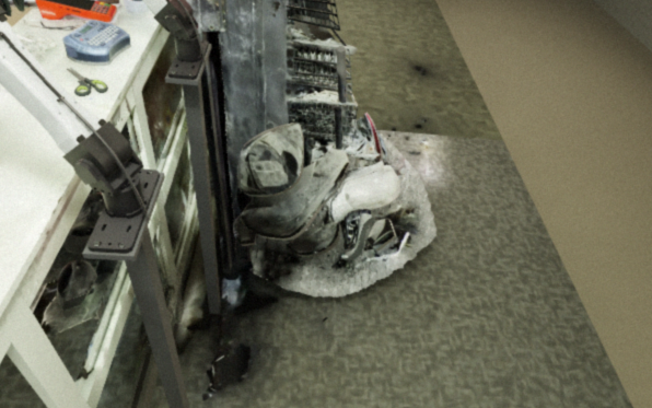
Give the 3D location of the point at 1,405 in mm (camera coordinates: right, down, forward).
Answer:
(-1181, 733, 1685)

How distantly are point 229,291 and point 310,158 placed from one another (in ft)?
2.42

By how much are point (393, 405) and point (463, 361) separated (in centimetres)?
39.1

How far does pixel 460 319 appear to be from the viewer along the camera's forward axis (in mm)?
2160

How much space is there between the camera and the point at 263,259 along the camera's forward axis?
201.4cm

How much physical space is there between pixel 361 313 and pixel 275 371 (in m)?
0.48

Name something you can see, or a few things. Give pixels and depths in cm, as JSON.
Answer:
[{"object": "green black scissors", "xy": [99, 90], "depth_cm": 109.6}, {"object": "orange card terminal", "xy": [62, 3], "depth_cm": 131.0}, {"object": "whitish headlight", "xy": [367, 197], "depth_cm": 204.4}, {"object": "blue grey label maker", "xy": [105, 42], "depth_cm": 118.8}]

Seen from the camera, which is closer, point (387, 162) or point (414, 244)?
point (414, 244)

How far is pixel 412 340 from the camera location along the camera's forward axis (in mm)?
2055

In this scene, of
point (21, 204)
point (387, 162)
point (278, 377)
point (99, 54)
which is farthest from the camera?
point (387, 162)

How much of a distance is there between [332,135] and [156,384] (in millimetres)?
1259

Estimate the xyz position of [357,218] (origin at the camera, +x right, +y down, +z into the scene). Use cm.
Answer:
(13.4, 6.1, 196.5)

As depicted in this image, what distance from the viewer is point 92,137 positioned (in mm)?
707

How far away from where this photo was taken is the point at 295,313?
6.862ft

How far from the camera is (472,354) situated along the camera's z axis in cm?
203.5

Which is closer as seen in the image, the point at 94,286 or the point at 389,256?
the point at 94,286

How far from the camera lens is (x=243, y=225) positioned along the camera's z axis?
5.831ft

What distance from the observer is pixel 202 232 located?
165.9 centimetres
